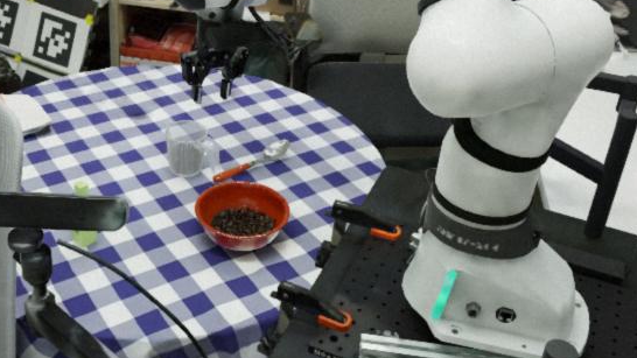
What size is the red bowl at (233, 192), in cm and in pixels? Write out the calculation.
True size ≈ 15.9 cm
Edge pixels: (196, 215), (289, 215)
Size in the image = 289 - 196 = 93 px
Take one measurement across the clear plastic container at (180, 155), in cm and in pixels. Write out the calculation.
True size ≈ 11.0 cm
Edge pixels: (191, 120), (191, 175)
Size in the image = 175 - 120 = 55 px
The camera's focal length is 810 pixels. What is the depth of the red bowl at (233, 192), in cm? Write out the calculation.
Distance from the camera = focal length · true size / size in the image = 810 · 15.9 / 93 = 138.5 cm
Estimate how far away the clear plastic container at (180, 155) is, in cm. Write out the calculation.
Distance from the camera = focal length · true size / size in the image = 810 · 11.0 / 55 = 162.0 cm
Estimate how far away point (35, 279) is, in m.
0.722
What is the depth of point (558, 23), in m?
0.838
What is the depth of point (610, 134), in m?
1.762
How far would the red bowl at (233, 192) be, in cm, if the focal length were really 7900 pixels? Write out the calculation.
Distance from the camera = focal length · true size / size in the image = 7900 · 15.9 / 93 = 1350.6 cm
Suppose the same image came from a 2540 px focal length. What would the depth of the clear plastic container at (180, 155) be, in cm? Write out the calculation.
Distance from the camera = focal length · true size / size in the image = 2540 · 11.0 / 55 = 508.0 cm
